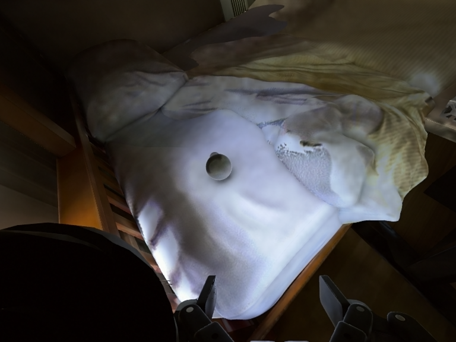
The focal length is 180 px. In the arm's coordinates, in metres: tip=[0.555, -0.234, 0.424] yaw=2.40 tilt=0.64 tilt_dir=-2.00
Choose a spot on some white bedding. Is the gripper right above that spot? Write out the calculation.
White bedding: pixel (281, 231)
Spot straight below the gripper: (289, 299)
Offset right in the image: about 0.010 m, ignoring height (the point only appears left of the landing spot because of the viewpoint)
Offset up in the image: about 0.093 m
Image right, in the arm's axes = (cos(yaw), sin(yaw)) = (cos(2.40), sin(2.40)) = (-0.737, 0.675)
Image up, in the arm's axes = (-sin(yaw), cos(yaw)) = (-0.675, -0.737)
Move = offset right * image right + offset up * image up = 0.010 * (-0.737, 0.675) + 0.093 * (-0.675, -0.737) = (-0.070, -0.062) m
New position = tip + move = (0.555, -0.234) + (-0.070, -0.062) = (0.485, -0.296) m
Distance to move = sqrt((-0.070)^2 + (-0.062)^2) = 0.094 m
Lined up (within 0.02 m)? 0.094 >= 0.02, so no
